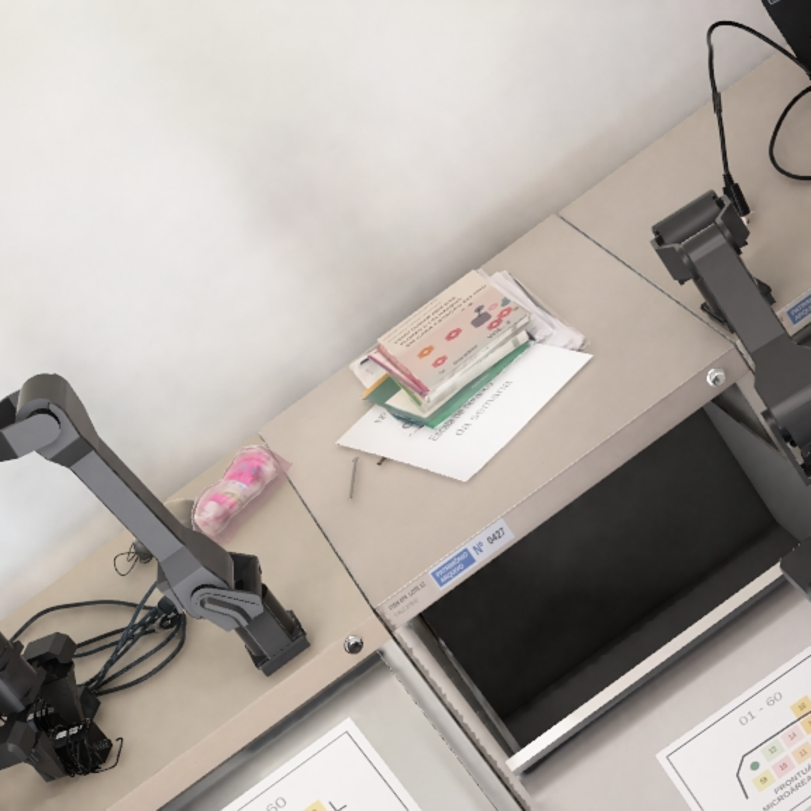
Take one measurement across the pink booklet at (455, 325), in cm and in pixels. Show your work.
Physical size ≈ 15.0 cm
Endpoints: (402, 366), (501, 291)
Size in the image = √((501 - 402)² + (366 - 291)²) = 124 px
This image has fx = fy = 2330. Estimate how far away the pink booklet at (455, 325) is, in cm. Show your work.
Distance from the camera = focal length · physical size / size in the image = 2330 · 15.0 / 124 = 281.9 cm
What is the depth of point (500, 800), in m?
2.58
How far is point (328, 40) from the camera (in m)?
2.89
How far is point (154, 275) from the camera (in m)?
2.93
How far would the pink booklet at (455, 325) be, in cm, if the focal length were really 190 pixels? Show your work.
Distance from the camera = focal length · physical size / size in the image = 190 · 15.0 / 124 = 23.0 cm
